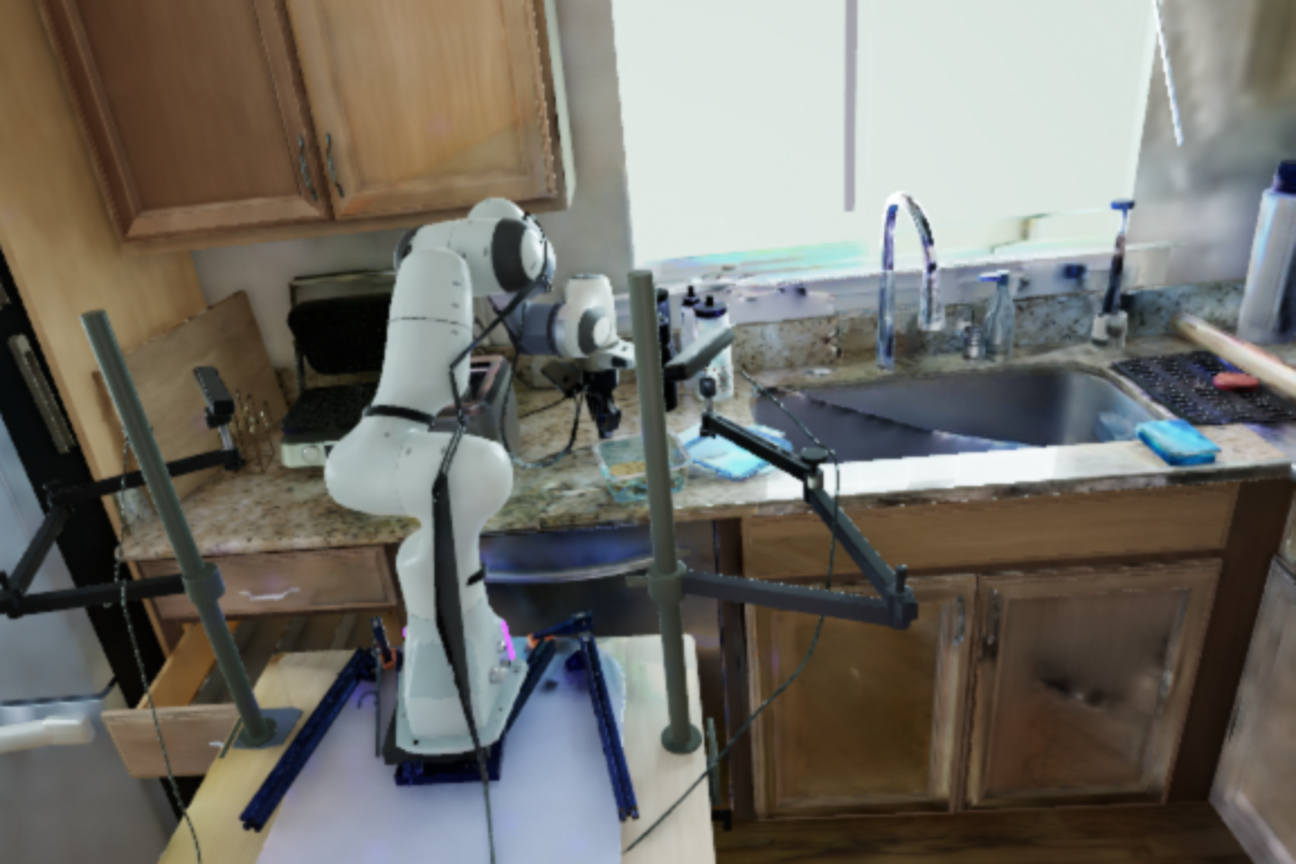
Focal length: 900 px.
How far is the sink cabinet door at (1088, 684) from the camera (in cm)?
172.8
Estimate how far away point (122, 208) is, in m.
1.744
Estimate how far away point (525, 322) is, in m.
1.622
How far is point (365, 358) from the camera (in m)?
2.109
